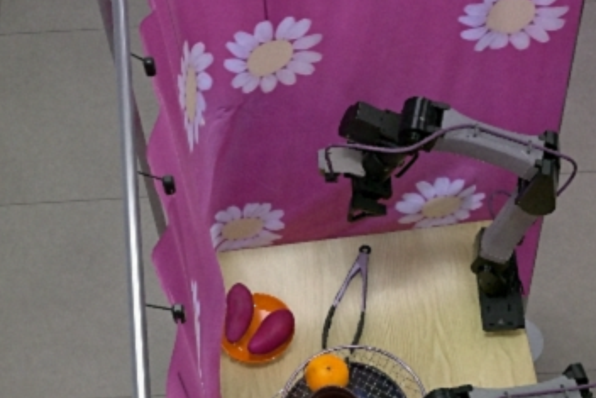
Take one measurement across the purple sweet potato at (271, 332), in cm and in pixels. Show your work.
Physical size ≈ 11.3 cm
Edge pixels: (251, 353), (291, 313)
Size in pixels = √((291 - 251)² + (353 - 313)²) = 57 px
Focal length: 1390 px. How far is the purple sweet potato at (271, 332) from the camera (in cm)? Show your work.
Depth = focal length × physical size / size in pixels = 1390 × 11.3 / 57 = 275.6 cm
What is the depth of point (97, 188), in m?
3.79
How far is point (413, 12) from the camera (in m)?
2.26
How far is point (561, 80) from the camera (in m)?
2.45
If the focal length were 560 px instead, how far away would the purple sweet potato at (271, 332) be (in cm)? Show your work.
Depth = focal length × physical size / size in pixels = 560 × 11.3 / 57 = 111.0 cm
